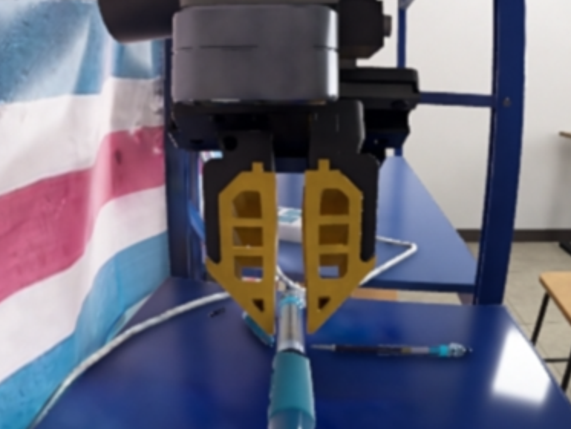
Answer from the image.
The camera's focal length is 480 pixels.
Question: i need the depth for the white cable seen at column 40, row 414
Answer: 32 cm

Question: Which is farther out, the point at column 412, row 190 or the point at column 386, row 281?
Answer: the point at column 412, row 190

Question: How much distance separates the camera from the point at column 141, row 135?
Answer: 50 cm

